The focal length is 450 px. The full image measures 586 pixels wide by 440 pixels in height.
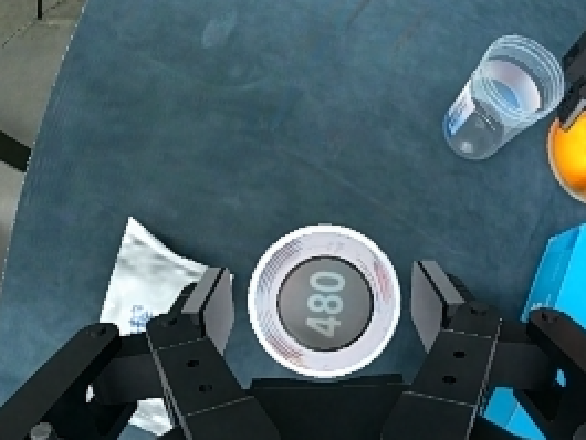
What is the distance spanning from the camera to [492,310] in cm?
10.6

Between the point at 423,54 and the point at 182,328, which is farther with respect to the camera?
the point at 423,54

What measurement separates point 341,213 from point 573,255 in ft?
0.599

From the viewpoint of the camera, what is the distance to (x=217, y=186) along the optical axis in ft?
1.184

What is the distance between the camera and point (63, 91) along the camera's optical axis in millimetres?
385

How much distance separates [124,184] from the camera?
0.366 metres

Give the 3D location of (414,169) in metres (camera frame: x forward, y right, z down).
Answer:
(0.354, 0.098, -0.042)

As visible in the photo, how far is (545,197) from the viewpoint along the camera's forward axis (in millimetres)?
345

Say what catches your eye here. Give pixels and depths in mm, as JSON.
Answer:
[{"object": "orange jelly", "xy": [576, 158], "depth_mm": 321}, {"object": "clear jar", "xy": [509, 65], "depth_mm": 281}]

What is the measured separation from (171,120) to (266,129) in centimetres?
8.3

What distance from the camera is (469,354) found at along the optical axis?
8.0cm

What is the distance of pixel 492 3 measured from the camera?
37.5 cm

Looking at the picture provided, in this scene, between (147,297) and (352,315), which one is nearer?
(352,315)

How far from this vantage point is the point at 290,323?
0.441 feet

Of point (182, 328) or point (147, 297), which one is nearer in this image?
point (182, 328)

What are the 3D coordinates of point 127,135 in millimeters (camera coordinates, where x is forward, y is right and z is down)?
(373, -145, -75)

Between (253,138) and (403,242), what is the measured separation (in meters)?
0.147

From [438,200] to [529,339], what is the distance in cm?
26.0
